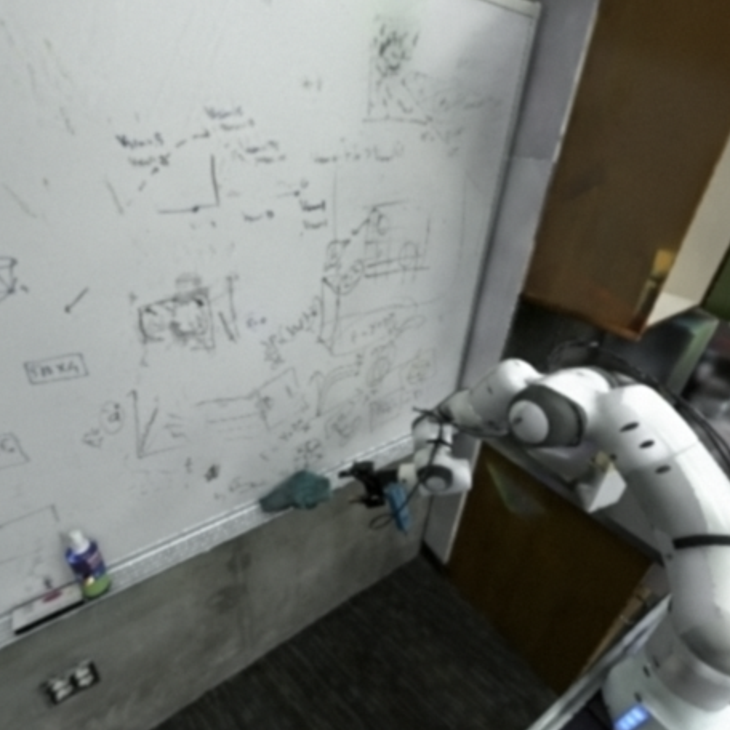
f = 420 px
Input: Tell me whether the spot at pixel (x=524, y=401) is closer to the camera than the marker sketch at (x=188, y=296). Reply YES or NO.
Output: YES.
Input: So how far away from us is the spot at pixel (x=303, y=409) in this picture in centimeters? A rough figure will do. Number only.
Output: 111
Input: How far is the spot at pixel (x=80, y=396) from where the picture was taken in centimeters? A rough figure will do. Number only.
Output: 76
Input: In this picture, how far from the camera is the spot at pixel (x=660, y=658) in centimeters? A rough figure will do. Number only.
Output: 62
Input: Find the distance between the spot at pixel (x=218, y=216) and the camera. (in centimeters) A rough figure will do. Number only.
Output: 77
